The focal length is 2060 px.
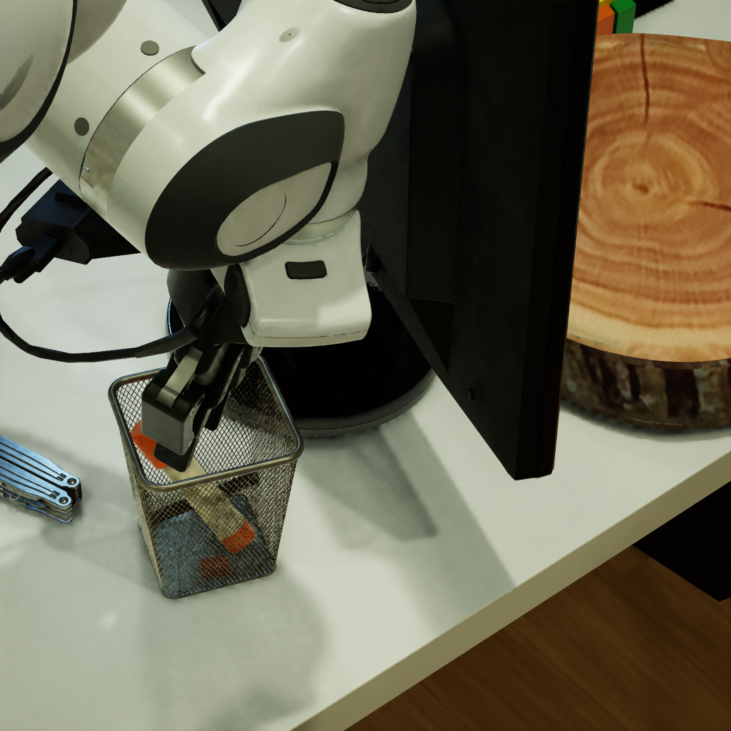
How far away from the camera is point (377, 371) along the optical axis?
4.488 ft

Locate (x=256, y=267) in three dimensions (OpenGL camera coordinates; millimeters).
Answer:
(-54, 48, -1019)

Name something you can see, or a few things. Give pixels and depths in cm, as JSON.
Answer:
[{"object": "mesh pen holder", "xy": [171, 571], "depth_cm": 125.3}]

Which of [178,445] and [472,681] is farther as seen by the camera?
[472,681]

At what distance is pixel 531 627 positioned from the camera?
2.169m

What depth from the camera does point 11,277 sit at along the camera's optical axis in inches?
40.19

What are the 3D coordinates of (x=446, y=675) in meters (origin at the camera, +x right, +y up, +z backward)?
(0.083, -0.319, -2.120)

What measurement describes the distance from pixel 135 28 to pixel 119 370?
0.486m

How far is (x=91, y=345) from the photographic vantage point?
55.34 inches

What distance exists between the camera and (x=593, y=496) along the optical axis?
51.59 inches

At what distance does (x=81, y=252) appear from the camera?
1.046m

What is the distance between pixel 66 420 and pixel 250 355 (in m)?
0.233

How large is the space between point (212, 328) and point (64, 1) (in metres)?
0.539

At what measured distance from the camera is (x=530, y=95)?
1.001 m

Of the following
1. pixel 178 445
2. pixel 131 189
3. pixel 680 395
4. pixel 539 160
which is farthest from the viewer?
pixel 680 395

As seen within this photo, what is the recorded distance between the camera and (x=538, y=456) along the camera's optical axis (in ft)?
3.786

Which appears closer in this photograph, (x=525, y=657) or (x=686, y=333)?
(x=686, y=333)

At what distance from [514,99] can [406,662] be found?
368 mm
